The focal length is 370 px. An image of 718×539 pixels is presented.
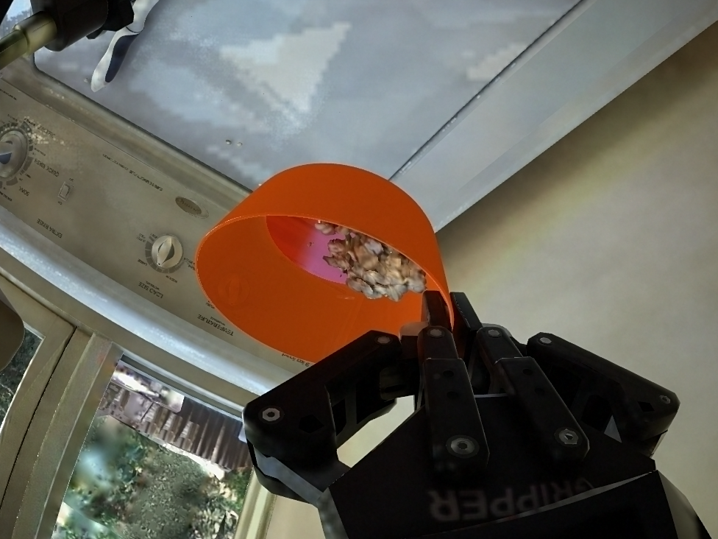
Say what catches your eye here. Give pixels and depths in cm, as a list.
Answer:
- washer cycle dial [6, 157]: 31.1 cm
- load size knob [162, 254]: 38.6 cm

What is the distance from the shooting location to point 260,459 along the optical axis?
8.4cm

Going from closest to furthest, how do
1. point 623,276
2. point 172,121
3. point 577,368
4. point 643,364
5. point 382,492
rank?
1. point 382,492
2. point 577,368
3. point 643,364
4. point 623,276
5. point 172,121

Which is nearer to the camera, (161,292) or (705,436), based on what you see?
(705,436)

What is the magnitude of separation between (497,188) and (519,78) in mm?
221

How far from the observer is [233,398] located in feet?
2.057

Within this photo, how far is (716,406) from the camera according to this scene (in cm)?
13.4

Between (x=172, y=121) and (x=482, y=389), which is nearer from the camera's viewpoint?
(x=482, y=389)

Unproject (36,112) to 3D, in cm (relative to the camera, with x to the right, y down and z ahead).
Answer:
(-43.6, -21.3, 33.6)

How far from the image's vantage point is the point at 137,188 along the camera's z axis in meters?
0.395

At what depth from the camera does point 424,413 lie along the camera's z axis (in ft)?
0.295

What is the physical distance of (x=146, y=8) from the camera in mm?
238

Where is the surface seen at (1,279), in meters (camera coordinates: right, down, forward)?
(-0.688, 0.016, 0.480)

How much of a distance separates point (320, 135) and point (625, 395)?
1.110 feet

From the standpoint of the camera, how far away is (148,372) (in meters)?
0.602

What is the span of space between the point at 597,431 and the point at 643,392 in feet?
0.080

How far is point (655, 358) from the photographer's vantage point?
0.189m

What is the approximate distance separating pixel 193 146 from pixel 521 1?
0.375m
